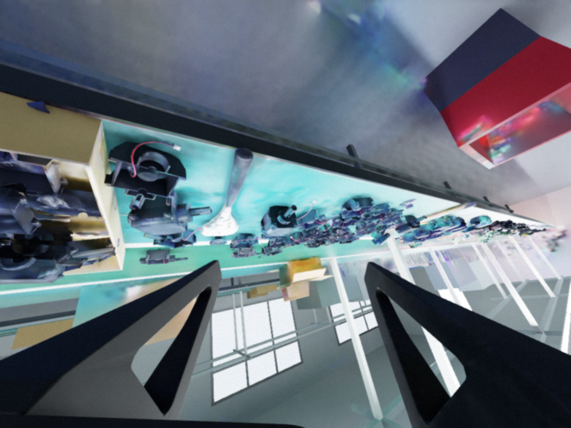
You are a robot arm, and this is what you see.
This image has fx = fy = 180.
### Which is the more faraway one, the carton near (301, 276) or the black housing near (132, 157)?
the carton

### Which is the more faraway one, the crate near (526, 108) or point (367, 411)?
point (367, 411)

### Which is the more faraway one, point (75, 323) or point (387, 272)?
point (75, 323)

### Which is the more faraway one, point (529, 72) or point (158, 201)?
point (529, 72)

### Which is the more faraway one, point (374, 239) or point (325, 248)?
point (325, 248)

### From the crate near (526, 108), how far is the carton near (301, 276)? Round it. Don't use digits.
one hundred nineteen centimetres

### Measure how far the black housing near (132, 157) and point (75, 323) are from each other. Round it. Don't use digits.
ninety-four centimetres

### What's the straight distance from point (325, 248) over to point (158, 201)? Round it. Don't use digits.
ninety centimetres

